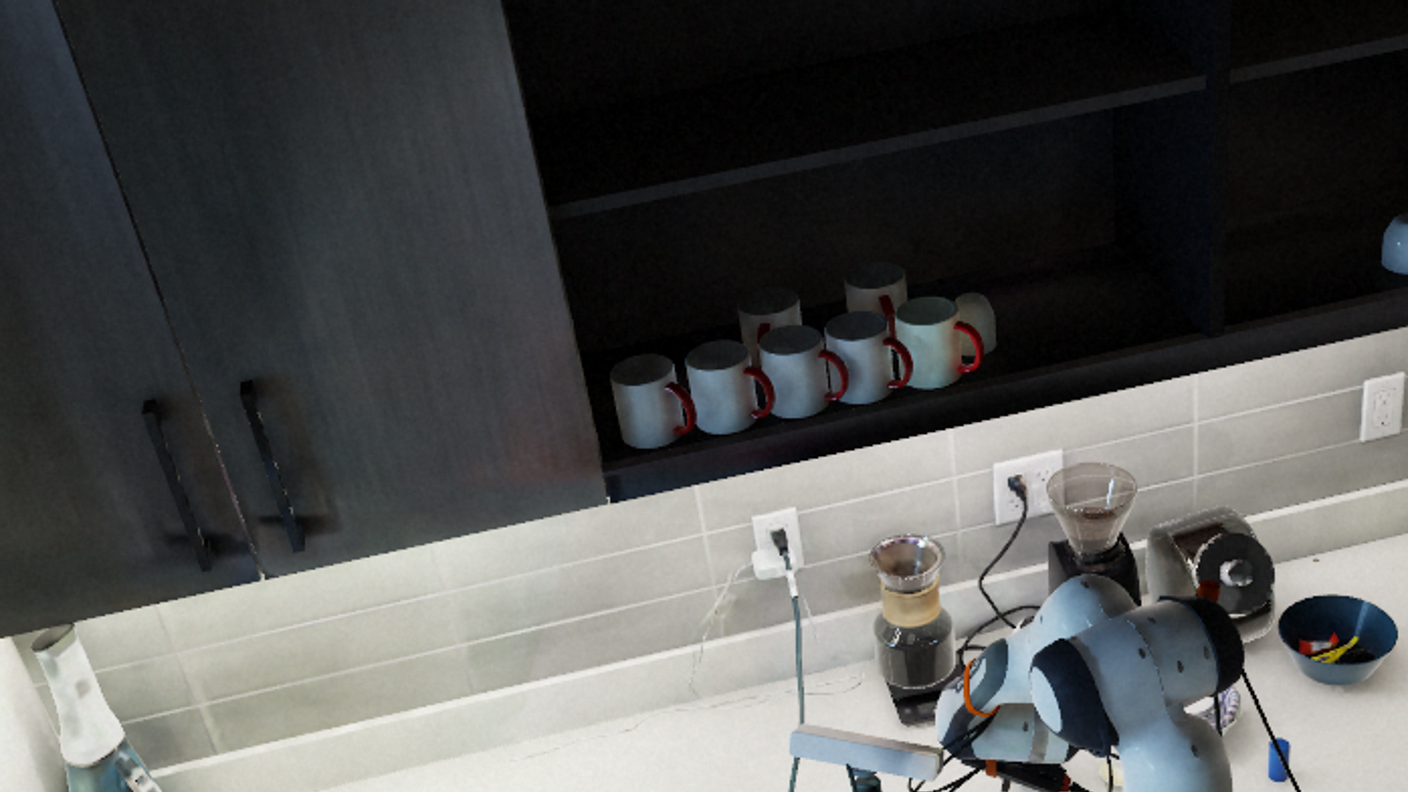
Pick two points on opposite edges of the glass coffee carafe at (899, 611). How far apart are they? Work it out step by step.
Actual size ≈ 11.0 cm
Edges: (876, 614), (943, 608)
Size in the image = √((943 − 876)² + (614 − 608)²) = 67 px
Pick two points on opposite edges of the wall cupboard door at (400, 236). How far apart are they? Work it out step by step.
Actual size ≈ 43.4 cm
Edges: (160, 290), (545, 205)
Size in the image = √((545 − 160)² + (290 − 205)²) = 394 px
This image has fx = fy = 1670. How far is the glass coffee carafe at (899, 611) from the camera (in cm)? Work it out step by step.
Depth = focal length × actual size ÷ size in the image = 1670 × 11.0 ÷ 67 = 274.2 cm
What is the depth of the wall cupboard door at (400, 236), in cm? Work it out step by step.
Depth = focal length × actual size ÷ size in the image = 1670 × 43.4 ÷ 394 = 184.0 cm
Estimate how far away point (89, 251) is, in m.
1.812
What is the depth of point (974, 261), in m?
2.418
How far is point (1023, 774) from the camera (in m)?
2.136
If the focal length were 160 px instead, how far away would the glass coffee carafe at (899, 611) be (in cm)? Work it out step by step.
Depth = focal length × actual size ÷ size in the image = 160 × 11.0 ÷ 67 = 26.3 cm
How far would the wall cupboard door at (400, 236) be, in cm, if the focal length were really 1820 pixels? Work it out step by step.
Depth = focal length × actual size ÷ size in the image = 1820 × 43.4 ÷ 394 = 200.5 cm
